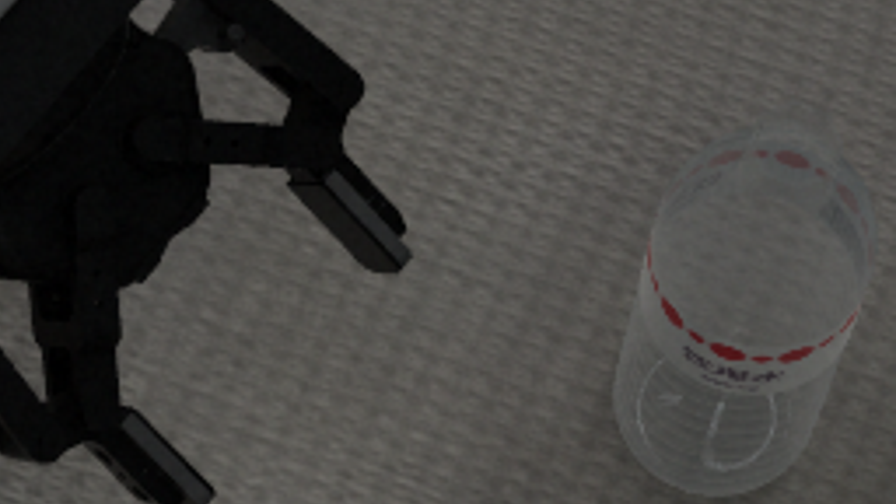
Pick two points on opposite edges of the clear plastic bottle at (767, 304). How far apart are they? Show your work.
Physical span ≈ 6.3 cm
Endpoints: (644, 263), (849, 332)
Span in the image = √((849 - 644)² + (332 - 263)²) = 216 px
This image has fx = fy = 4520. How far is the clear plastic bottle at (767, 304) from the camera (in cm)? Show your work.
Depth = focal length · physical span / span in the image = 4520 · 6.3 / 216 = 131.8 cm
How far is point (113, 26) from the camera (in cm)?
119.0
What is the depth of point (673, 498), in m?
1.448
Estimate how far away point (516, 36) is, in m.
1.512
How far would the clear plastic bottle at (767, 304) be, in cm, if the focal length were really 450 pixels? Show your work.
Depth = focal length · physical span / span in the image = 450 · 6.3 / 216 = 13.1 cm
